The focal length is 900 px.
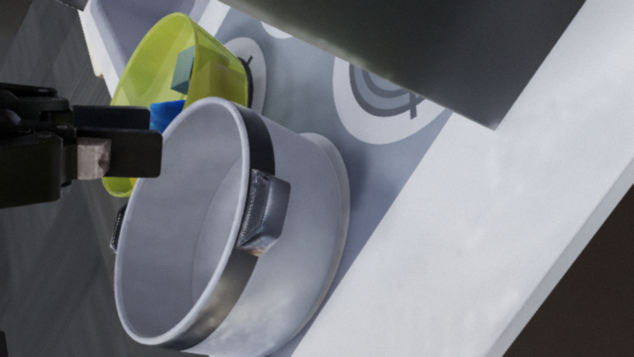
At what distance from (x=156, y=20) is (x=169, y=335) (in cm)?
53.2

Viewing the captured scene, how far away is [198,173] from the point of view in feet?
1.632

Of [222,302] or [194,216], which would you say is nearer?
[222,302]

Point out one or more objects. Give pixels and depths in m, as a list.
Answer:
- grey pot (232, 229): 0.385 m

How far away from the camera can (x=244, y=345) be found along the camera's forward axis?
0.420m

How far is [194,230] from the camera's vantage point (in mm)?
506

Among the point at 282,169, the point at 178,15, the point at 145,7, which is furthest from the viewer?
the point at 145,7

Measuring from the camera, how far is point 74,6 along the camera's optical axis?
35.27 inches

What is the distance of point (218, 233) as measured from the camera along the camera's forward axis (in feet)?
1.677

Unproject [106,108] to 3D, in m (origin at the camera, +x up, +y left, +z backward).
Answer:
(0.034, 0.104, -0.441)

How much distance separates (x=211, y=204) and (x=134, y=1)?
1.376 feet

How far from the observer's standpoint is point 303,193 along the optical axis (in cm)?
41.0

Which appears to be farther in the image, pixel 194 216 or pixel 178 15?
pixel 178 15

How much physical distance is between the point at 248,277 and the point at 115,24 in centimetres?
47.8

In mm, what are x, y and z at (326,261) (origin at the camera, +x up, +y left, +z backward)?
(-38, -4, -414)

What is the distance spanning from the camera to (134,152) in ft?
1.339

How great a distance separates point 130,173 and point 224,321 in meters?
0.080

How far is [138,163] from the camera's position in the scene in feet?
1.345
